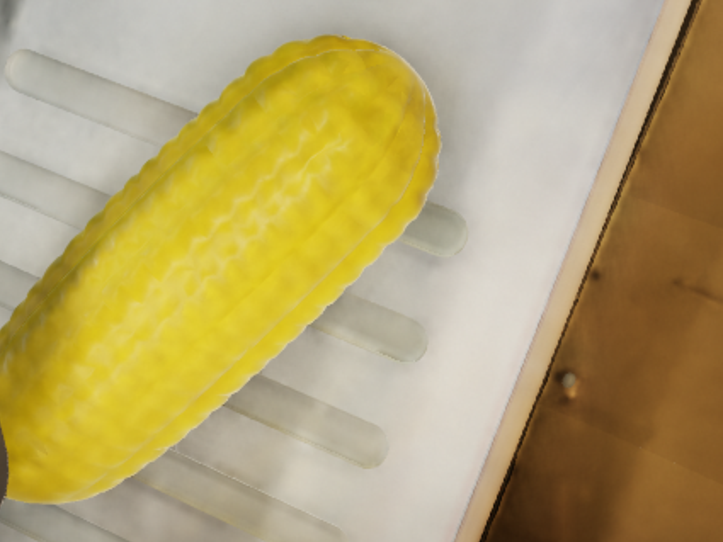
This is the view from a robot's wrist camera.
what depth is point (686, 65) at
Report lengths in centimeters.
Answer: 24 centimeters
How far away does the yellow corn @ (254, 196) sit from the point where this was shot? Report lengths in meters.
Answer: 0.14 meters
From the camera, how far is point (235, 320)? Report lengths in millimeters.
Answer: 143 millimeters
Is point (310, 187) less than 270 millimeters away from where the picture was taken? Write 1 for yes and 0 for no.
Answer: 1
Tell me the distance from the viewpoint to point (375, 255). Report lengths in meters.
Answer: 0.15 meters
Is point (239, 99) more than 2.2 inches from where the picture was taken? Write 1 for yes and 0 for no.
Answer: 1
